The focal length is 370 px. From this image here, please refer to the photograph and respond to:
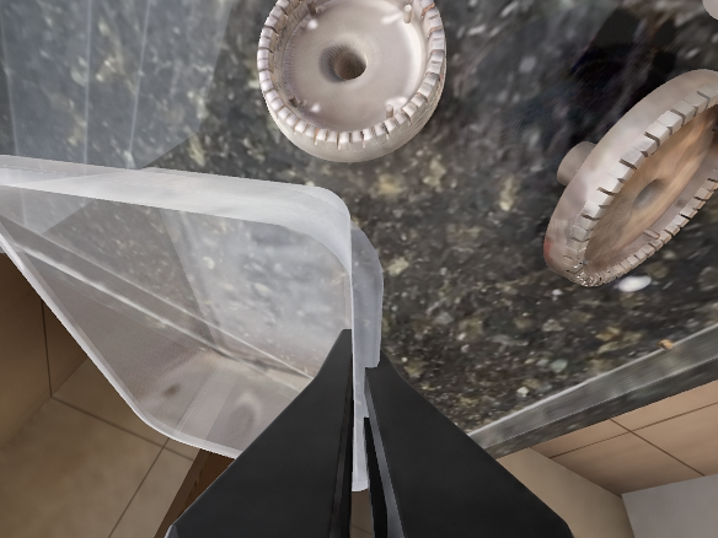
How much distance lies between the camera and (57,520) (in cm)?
87.4

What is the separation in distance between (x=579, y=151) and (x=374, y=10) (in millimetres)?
99

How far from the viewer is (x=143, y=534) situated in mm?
940

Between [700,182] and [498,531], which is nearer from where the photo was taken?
[498,531]

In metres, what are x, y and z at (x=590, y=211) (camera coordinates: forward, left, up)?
(0.124, -0.076, 0.019)

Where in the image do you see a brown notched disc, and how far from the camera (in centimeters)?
(599, 211), 12.2 centimeters

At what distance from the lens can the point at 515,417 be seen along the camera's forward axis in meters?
0.30

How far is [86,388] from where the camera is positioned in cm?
107.5

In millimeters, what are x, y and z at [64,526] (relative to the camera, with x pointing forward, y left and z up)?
(874, 735, -643)

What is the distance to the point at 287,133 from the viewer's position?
138 mm

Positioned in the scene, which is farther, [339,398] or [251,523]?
[339,398]

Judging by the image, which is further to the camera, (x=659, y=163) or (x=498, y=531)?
(x=659, y=163)

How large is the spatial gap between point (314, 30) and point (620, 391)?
26.6 centimetres

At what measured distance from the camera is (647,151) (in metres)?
0.11

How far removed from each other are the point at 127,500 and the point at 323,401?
49.33 inches

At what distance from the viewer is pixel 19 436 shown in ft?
3.06

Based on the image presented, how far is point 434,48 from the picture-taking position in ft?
0.42

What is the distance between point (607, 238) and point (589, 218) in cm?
3.8
